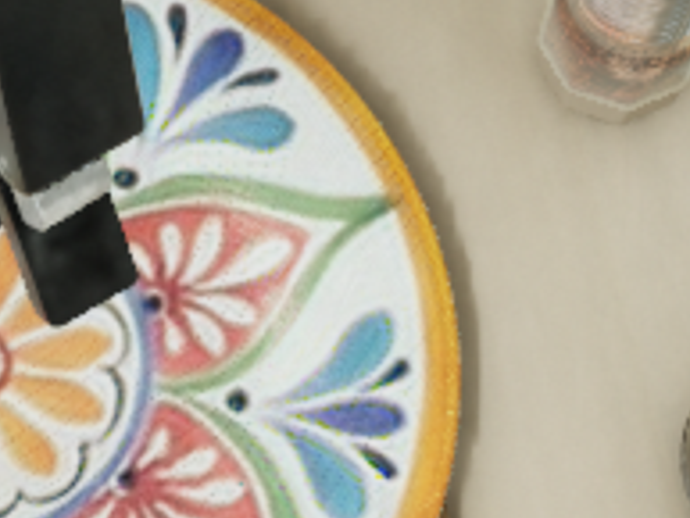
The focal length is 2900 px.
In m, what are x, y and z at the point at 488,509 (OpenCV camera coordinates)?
(0.038, 0.067, 0.786)

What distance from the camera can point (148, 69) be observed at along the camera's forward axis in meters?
0.809

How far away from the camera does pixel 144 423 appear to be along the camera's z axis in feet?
2.556

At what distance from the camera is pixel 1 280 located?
79.1 cm

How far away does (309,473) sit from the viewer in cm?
77.1

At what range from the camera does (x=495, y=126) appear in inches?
32.56

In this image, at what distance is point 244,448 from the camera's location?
2.552 feet

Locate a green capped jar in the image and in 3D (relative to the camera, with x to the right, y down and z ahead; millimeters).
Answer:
[602,62], at (70, -53, 793)

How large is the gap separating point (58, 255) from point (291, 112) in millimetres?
237

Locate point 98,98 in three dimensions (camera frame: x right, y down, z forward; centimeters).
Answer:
(-4.5, -3.0, 53.1)

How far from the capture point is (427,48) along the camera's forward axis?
83.4cm

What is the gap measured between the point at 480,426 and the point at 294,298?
0.062m

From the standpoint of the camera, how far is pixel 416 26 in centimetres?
83.6

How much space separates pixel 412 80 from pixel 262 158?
0.183 feet
